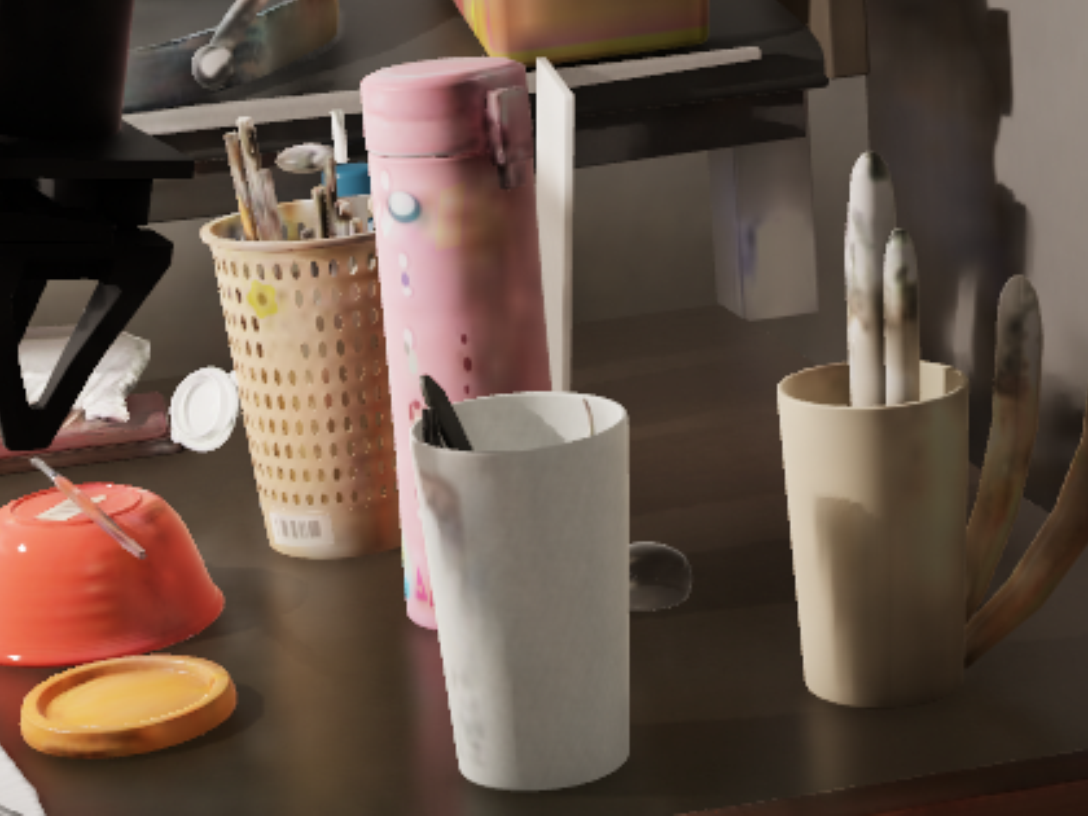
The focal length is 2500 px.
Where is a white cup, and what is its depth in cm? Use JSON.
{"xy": [555, 591], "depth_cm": 81.0}
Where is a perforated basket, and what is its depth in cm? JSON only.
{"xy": [327, 498], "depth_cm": 109.0}
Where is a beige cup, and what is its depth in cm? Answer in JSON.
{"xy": [902, 472], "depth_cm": 84.7}
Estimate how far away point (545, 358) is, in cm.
97.9
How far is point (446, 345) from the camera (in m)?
0.958
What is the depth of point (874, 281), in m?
0.854
